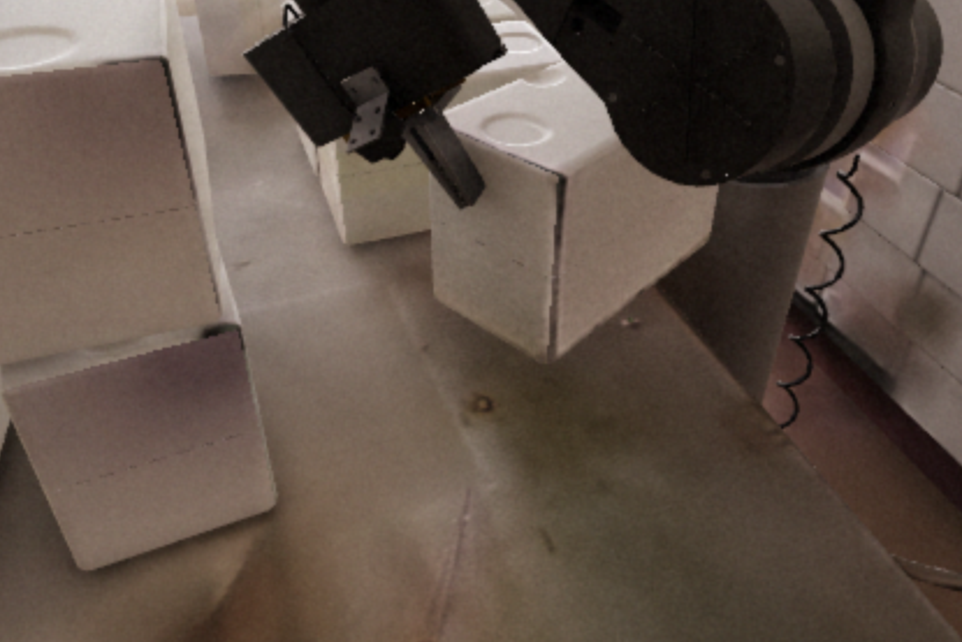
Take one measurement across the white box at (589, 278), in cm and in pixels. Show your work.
Actual span ≈ 19.2 cm
Edge pixels: (436, 297), (674, 268)
Span in pixels = √((674 - 436)² + (297 - 268)²) = 240 px
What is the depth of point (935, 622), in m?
0.48
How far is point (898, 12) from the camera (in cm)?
30.6
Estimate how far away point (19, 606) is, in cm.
47.5
